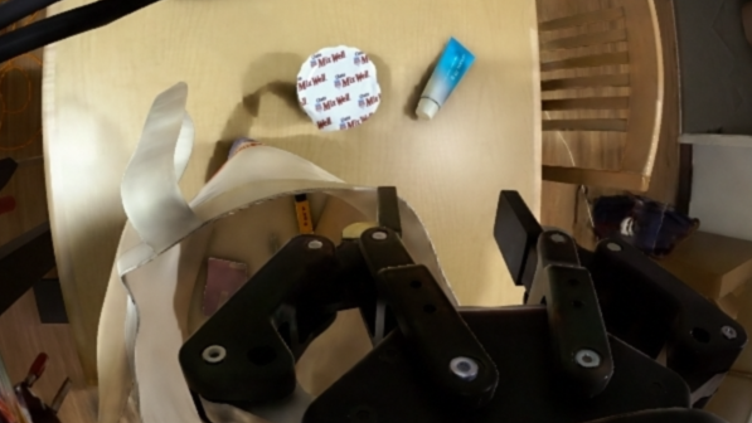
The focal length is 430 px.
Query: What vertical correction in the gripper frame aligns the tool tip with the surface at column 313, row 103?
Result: 24 mm down
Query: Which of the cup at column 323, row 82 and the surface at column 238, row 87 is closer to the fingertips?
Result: the cup at column 323, row 82
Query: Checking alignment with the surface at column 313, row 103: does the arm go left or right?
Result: left
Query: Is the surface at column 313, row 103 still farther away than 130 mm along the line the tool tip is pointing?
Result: yes
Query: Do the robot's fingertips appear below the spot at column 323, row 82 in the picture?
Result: yes
